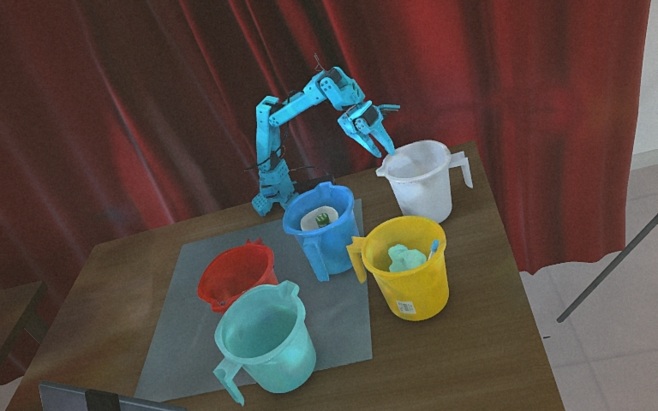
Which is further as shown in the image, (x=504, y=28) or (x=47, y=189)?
(x=47, y=189)

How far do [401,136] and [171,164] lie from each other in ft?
2.105

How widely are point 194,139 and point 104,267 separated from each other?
0.433 metres

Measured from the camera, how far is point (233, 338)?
2.554 feet

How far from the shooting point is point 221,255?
89.6 cm

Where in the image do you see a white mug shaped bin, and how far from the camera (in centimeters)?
[415,187], 90.2 centimeters

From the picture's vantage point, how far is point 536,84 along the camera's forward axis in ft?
4.418

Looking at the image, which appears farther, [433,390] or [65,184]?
[65,184]

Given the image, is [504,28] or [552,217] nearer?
[504,28]

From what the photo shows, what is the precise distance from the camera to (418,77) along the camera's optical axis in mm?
1324

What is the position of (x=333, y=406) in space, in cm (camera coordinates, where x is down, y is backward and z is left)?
(27.6, -74.3, -0.6)

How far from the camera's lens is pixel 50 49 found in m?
1.304

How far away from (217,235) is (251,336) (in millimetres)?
395

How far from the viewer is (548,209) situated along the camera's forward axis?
62.45 inches

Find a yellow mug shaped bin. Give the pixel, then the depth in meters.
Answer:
[415, 304], 0.780 meters

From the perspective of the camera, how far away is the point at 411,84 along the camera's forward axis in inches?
53.12

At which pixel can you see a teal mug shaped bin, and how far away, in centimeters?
(284, 353), 71.7 centimeters

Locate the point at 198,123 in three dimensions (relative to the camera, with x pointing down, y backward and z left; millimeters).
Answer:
(-218, -1440, 348)

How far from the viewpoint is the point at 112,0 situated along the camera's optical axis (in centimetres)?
125.1

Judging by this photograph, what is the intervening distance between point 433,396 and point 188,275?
1.882 feet
